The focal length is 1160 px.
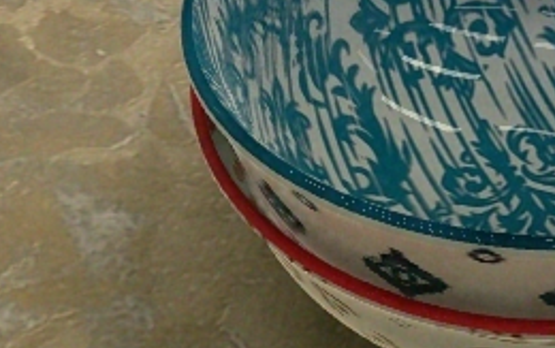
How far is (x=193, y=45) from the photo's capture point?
0.19m

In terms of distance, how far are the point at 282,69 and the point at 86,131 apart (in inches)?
2.90

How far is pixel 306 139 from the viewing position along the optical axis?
0.746 feet

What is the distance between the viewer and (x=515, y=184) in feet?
0.76

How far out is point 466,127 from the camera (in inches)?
9.56

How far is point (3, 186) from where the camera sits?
27.4cm

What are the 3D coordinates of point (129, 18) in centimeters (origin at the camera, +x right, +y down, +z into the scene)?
(-3.9, -4.1, 31.1)

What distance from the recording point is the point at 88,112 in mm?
289

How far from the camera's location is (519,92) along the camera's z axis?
0.808 ft

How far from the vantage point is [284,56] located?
230 mm

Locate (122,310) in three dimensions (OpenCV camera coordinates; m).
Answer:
(-0.033, 0.029, 0.248)

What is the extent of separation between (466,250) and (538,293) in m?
0.02

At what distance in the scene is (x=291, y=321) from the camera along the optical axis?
243mm

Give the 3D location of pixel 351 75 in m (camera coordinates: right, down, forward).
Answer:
(0.015, -0.020, 0.242)
